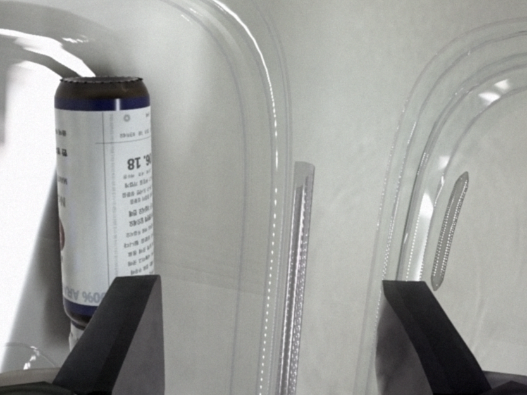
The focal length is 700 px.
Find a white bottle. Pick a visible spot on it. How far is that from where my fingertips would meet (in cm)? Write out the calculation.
Where the fingertips would meet: pixel (264, 333), depth: about 11.4 cm
White bottle: pixel (109, 110), depth: about 16.9 cm
Forward = object depth - fingertip depth = 16.9 - 11.4 = 5.5 cm
Right of the fingertips: about -3.7 cm
Down from the fingertips: about -4.0 cm
Straight-line distance = sqrt(forward^2 + right^2 + down^2) = sqrt(5.5^2 + (-3.7)^2 + (-4.0)^2) = 7.7 cm
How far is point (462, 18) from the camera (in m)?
0.263
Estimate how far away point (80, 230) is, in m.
0.174
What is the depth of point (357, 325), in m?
0.260
